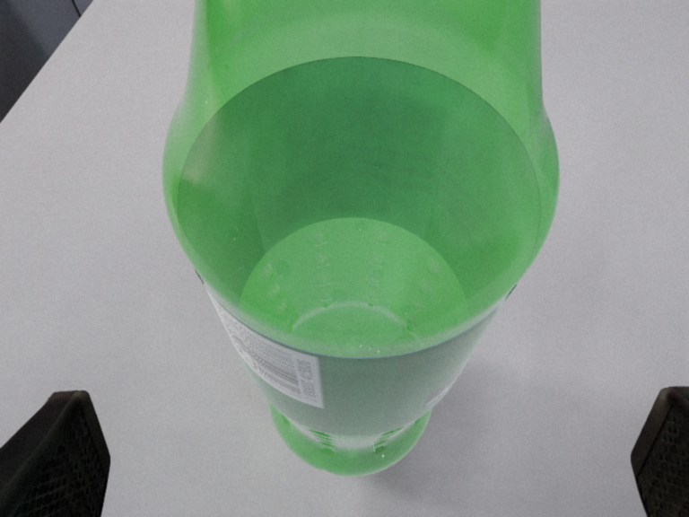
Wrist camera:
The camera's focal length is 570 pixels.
> What distance is the green bottle located at x=300, y=135 from the camera at (cm)?
about 5.7 cm
> For the spot at pixel x=184, y=48 and the spot at pixel x=104, y=509, which is farther from the camera?
the spot at pixel x=184, y=48
> Would you say the spot at pixel x=4, y=497 lies more than 4.8 cm from where the camera is?
yes
> Less than 17 cm between the lens and the spot at pixel x=385, y=486?
no
> Depth-wise, which is further back, the spot at pixel x=48, y=30 or the spot at pixel x=233, y=407?
the spot at pixel x=48, y=30
> Compute the depth of the spot at pixel x=530, y=362 in camera coordinates. In cm, please.
about 24.6 cm
> For the log: distance between the spot at pixel x=233, y=407 and the green bottle located at x=300, y=135 (cm)?
about 19.9 cm
> From the spot at pixel x=104, y=509, how far is the spot at pixel x=530, y=362 (cm)?
about 18.3 cm
